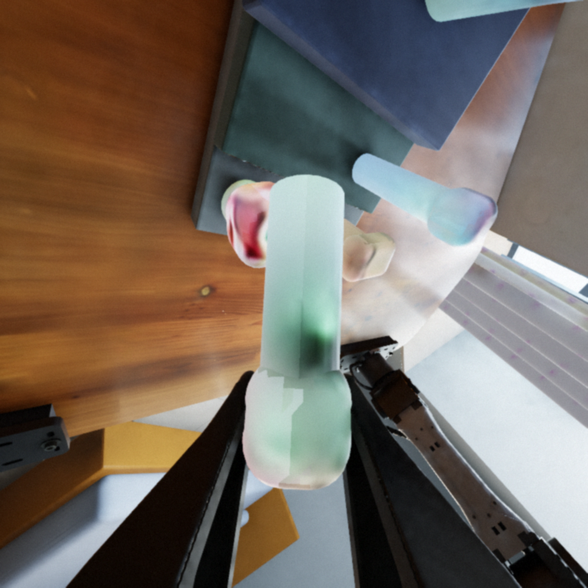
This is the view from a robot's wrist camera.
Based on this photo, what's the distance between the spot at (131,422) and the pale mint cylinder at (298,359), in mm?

1834

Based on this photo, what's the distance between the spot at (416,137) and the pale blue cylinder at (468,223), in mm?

103

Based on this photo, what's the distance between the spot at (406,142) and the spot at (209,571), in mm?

281

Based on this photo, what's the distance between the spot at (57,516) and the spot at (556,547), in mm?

1809

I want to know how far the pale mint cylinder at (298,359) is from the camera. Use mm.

75

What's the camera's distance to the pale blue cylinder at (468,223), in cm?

13.3

